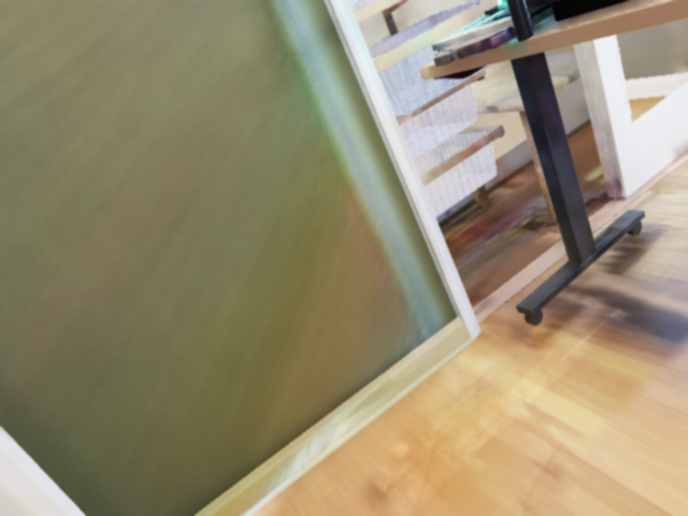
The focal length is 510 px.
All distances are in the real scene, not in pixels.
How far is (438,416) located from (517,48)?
952 millimetres

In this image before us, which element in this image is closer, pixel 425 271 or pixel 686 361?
pixel 686 361

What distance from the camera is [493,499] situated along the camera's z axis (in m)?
1.131

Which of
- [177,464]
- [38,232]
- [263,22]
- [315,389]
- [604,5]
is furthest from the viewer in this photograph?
[315,389]

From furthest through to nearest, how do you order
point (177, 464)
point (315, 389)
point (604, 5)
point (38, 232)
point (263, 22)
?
point (315, 389) > point (177, 464) > point (263, 22) > point (38, 232) > point (604, 5)

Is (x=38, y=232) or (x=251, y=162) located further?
(x=251, y=162)

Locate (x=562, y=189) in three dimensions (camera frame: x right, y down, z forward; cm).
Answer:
(64.8, -20.2, 150.3)

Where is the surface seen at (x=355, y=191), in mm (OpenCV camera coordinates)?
(30, -178, 1363)

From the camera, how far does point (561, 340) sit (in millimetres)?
1464

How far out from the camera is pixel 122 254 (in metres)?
1.145

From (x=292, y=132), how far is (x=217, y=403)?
2.361 ft

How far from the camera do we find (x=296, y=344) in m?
1.379

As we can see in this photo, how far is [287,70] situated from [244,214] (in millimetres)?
362

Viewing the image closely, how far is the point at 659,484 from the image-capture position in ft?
3.310

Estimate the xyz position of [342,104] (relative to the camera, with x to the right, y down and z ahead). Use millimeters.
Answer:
(-4, -392, 1298)

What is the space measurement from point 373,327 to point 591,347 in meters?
0.601

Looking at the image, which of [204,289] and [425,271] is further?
[425,271]

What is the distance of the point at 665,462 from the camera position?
1040mm

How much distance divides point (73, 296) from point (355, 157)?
75.2 cm

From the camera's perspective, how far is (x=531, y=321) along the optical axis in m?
1.545

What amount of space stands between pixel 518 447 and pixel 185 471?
842mm

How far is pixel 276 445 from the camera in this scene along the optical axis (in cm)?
141.6

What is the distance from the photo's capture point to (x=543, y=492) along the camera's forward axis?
1095 mm
